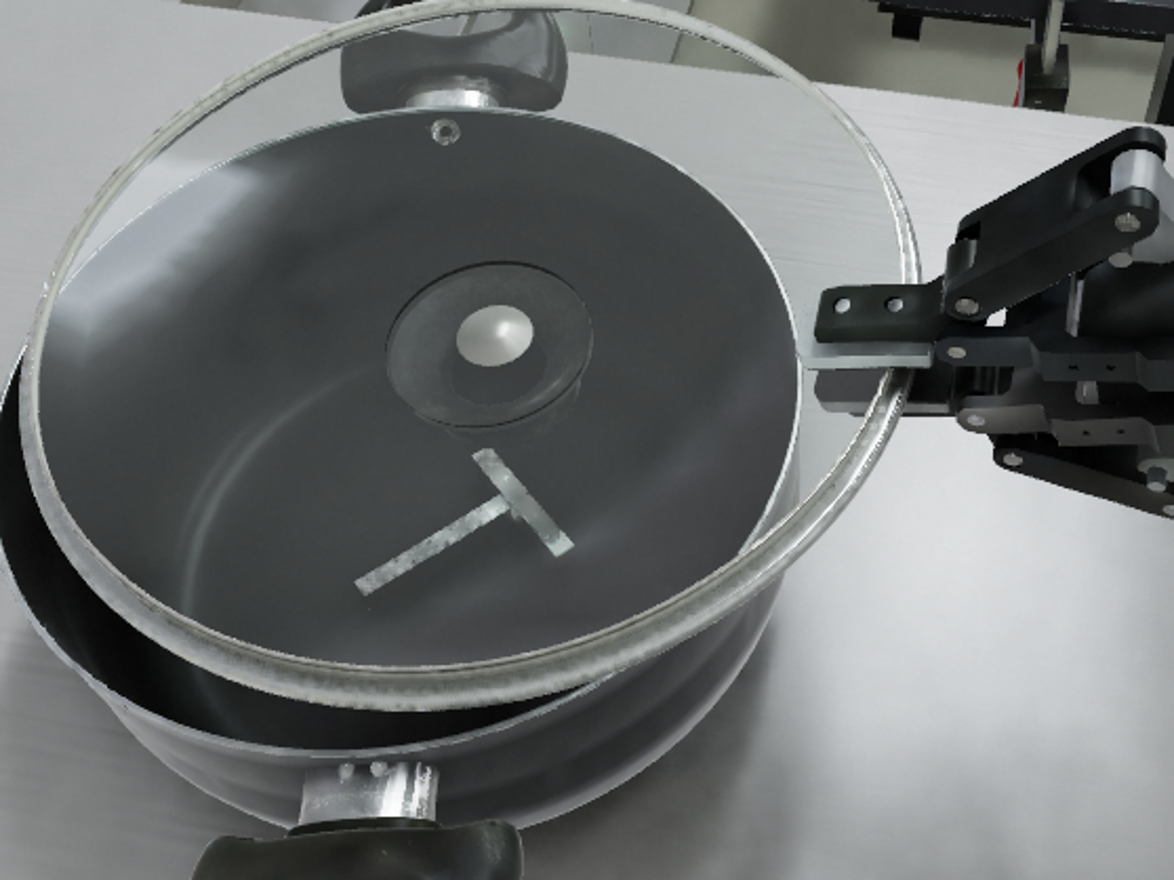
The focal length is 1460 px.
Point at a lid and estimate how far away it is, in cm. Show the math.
Position in the image: (316, 331)
Edges: (33, 496), (906, 205)
Apparent size = √((906 - 33)² + (496 - 205)²) = 920 px
Real size ≈ 24.5 cm
Distance = focal length · real size / apparent size = 1460 · 24.5 / 920 = 38.9 cm
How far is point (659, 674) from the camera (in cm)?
40.8
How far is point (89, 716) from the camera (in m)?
0.492
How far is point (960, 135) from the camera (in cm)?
65.4
